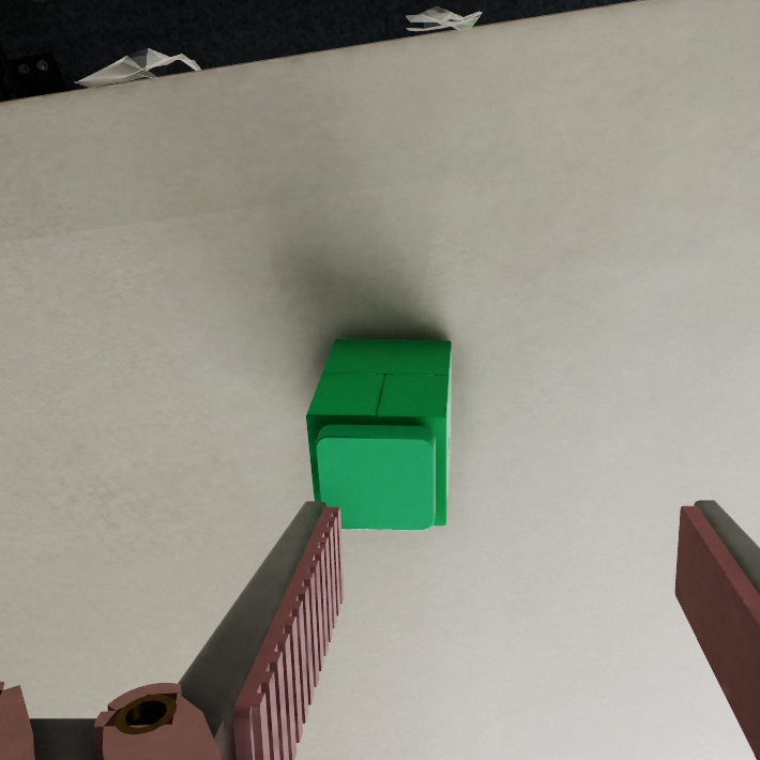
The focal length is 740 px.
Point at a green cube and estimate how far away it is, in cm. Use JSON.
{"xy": [385, 459], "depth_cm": 16.5}
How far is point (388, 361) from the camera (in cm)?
18.8
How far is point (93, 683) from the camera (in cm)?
26.3
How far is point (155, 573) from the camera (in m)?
0.24
